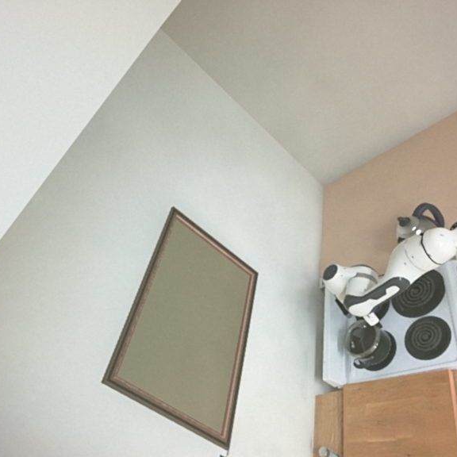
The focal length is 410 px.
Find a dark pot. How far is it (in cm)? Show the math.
Pixel: (374, 355)
Opposite edges: (355, 367), (388, 337)
Apparent size = √((388 − 355)² + (367 − 337)²) = 45 px
Actual size ≈ 19.9 cm
Depth = focal length × actual size ÷ apparent size = 410 × 19.9 ÷ 45 = 181.3 cm
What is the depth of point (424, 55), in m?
2.232
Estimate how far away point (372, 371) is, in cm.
180.9
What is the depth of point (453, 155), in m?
2.212
